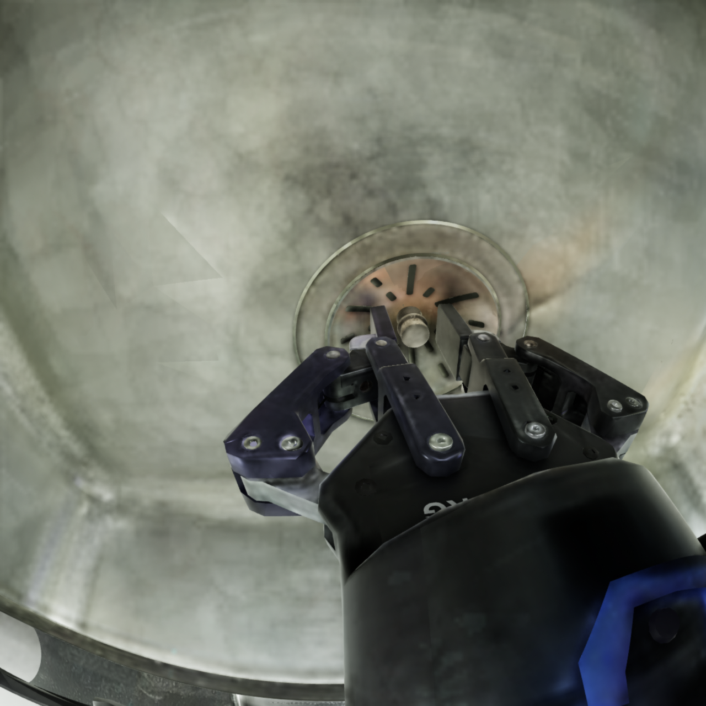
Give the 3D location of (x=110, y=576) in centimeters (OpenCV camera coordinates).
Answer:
(-17.0, 15.7, 16.5)

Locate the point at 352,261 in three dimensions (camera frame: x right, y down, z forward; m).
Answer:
(0.000, -0.037, 0.137)

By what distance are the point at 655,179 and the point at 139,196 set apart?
0.757 feet

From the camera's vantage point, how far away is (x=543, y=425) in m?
0.078

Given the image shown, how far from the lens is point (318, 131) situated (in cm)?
10.3

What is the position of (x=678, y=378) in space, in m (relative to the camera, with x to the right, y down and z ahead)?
(0.254, 0.020, 0.186)

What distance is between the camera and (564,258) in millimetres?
135

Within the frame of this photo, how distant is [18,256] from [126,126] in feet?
0.307

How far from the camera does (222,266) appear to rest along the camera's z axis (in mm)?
132

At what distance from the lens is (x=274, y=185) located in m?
0.114

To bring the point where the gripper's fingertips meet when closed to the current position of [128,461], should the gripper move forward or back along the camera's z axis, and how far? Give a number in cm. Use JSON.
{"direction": "forward", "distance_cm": 3.6}

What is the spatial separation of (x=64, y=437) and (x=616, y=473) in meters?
0.292

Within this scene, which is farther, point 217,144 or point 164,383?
point 164,383

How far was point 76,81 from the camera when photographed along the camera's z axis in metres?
0.074

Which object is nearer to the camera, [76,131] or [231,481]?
[76,131]

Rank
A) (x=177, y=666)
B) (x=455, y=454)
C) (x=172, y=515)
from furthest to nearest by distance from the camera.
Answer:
(x=172, y=515) → (x=177, y=666) → (x=455, y=454)

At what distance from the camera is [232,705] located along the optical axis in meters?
0.136

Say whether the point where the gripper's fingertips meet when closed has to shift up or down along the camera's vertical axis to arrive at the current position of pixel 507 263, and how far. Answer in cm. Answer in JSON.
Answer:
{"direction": "up", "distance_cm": 2.4}

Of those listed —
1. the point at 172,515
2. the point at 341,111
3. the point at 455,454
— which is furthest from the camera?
the point at 172,515

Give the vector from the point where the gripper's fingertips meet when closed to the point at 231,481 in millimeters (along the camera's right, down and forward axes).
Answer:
(-113, 103, 45)

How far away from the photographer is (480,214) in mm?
125

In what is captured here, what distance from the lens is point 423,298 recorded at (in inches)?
6.73

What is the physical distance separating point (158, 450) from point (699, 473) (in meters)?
0.424

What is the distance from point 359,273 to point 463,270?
0.152ft

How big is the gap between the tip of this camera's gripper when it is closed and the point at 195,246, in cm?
10.8

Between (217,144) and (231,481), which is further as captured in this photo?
(231,481)

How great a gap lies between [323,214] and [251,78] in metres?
0.059
